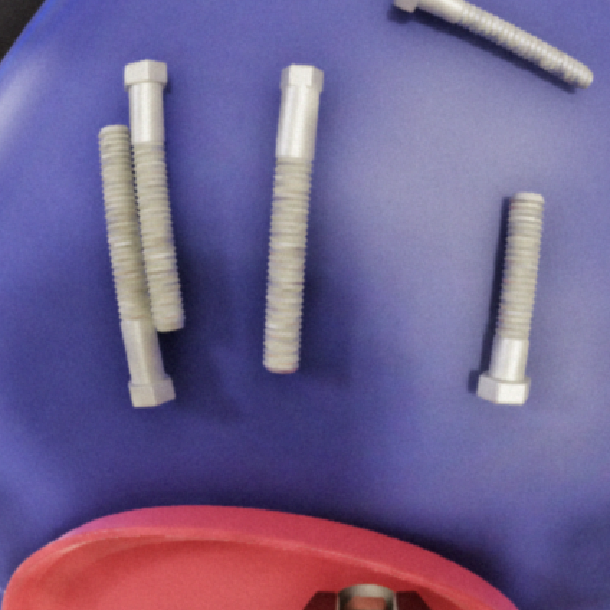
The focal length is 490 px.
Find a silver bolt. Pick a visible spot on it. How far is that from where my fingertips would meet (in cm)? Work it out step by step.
Where the fingertips would meet: pixel (360, 609), depth ~ 7.7 cm
Silver bolt: pixel (287, 331), depth ~ 7.0 cm
Forward = object depth - fingertip depth = 7.0 - 7.7 = -0.7 cm
Right of the fingertips ~ -1.1 cm
Down from the fingertips ~ -5.6 cm
Straight-line distance = sqrt(forward**2 + right**2 + down**2) = sqrt((-0.7)**2 + (-1.1)**2 + (-5.6)**2) = 5.7 cm
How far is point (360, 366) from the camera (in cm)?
7.6
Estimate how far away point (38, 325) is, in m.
0.075
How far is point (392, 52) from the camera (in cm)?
7.1
